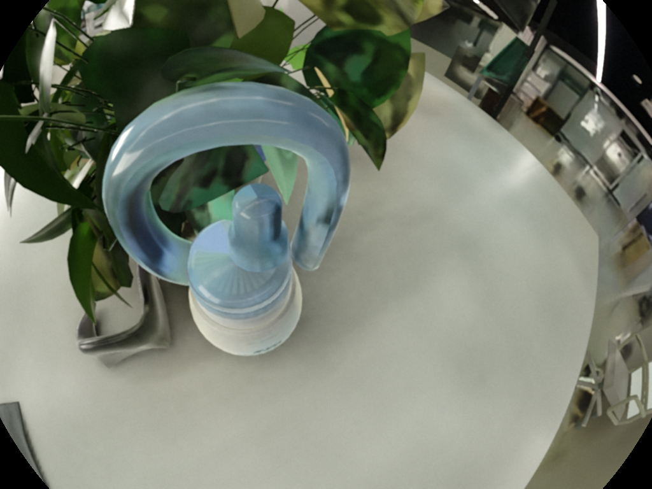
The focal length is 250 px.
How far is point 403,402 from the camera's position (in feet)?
0.715

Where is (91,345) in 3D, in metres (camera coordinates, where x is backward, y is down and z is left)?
(-0.121, 0.075, 0.175)

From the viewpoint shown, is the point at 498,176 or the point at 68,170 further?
the point at 498,176

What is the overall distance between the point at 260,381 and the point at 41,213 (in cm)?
43.8

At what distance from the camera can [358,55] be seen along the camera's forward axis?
14.0 cm

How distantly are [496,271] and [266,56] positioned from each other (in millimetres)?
416

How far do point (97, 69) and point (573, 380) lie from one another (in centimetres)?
69.3

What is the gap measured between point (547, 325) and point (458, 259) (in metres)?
0.226

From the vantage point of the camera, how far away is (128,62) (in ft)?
0.251

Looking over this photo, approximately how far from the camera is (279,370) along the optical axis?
21.5 centimetres

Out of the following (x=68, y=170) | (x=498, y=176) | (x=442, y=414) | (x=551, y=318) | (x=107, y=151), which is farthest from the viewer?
(x=498, y=176)

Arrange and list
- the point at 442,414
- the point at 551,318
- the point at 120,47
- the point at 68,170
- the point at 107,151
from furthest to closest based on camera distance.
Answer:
the point at 551,318 → the point at 442,414 → the point at 68,170 → the point at 107,151 → the point at 120,47

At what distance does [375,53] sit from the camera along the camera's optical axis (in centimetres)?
13.5

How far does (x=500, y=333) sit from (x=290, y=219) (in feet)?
1.079

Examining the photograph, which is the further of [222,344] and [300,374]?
[300,374]

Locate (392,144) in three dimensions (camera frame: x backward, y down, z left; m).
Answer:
(-0.466, -0.197, -0.132)

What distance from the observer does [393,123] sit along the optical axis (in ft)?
0.722

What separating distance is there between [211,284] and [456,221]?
0.382 metres

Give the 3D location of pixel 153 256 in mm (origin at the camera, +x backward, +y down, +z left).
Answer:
(-110, 6, 89)

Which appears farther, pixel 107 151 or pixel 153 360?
pixel 153 360

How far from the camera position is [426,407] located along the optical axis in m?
0.217

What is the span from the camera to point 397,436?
0.196 metres

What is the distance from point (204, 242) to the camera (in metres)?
0.141
